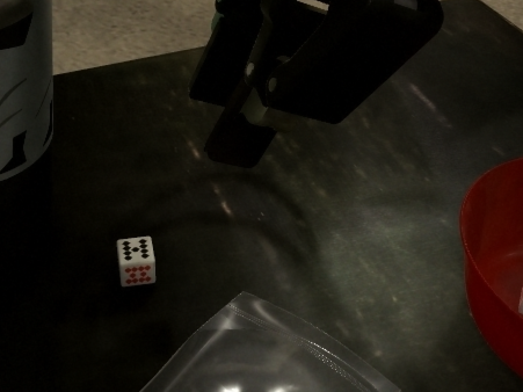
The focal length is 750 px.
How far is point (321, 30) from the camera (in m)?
0.226
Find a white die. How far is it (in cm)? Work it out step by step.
Location: (133, 260)
Edge pixels: (133, 237), (139, 285)
Size in the image = sqrt((139 - 133)^2 + (285 - 237)^2) = 48 px
True size: about 2.1 cm
Distance from the camera = focal length * true size / size in the image = 750 * 2.1 / 48 = 32.8 cm
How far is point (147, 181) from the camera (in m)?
0.399
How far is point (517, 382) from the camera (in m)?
0.309
